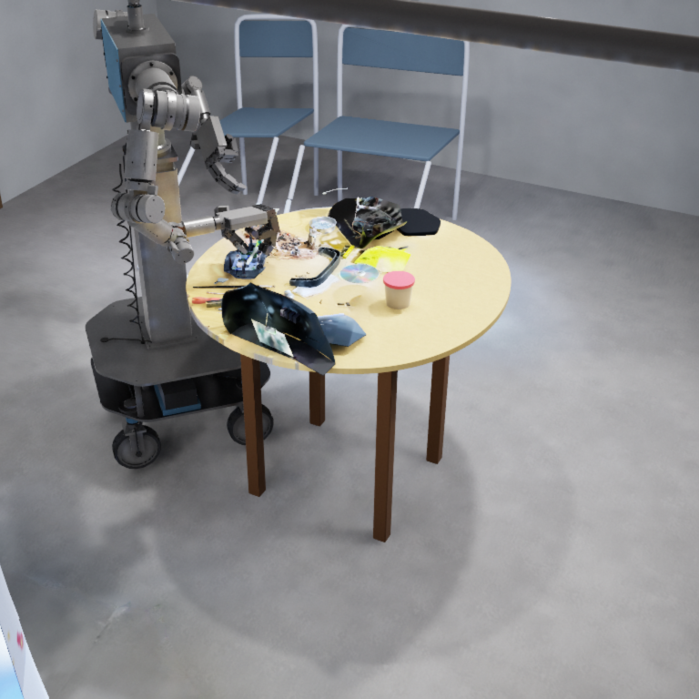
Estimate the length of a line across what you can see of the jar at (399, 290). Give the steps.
Physical size ≈ 11.5 cm
Edges: (399, 270), (399, 309)
Size in pixels = 309 - 270 = 39 px
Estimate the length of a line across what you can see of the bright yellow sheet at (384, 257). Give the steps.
Physical size ≈ 14.2 cm
Edges: (364, 251), (405, 265)
Size in pixels = √((405 - 364)² + (265 - 251)²) = 43 px
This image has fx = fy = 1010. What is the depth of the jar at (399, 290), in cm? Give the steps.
Depth = focal length × physical size / size in pixels = 1010 × 11.5 / 39 = 297.8 cm
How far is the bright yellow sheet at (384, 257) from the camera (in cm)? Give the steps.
Depth = focal length × physical size / size in pixels = 1010 × 14.2 / 43 = 333.5 cm
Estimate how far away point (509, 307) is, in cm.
447.1
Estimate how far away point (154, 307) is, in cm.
338.8
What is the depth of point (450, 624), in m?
2.98
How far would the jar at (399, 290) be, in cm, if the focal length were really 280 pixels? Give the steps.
Depth = focal length × physical size / size in pixels = 280 × 11.5 / 39 = 82.6 cm
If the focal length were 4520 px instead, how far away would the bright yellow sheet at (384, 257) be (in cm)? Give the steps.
Depth = focal length × physical size / size in pixels = 4520 × 14.2 / 43 = 1492.7 cm
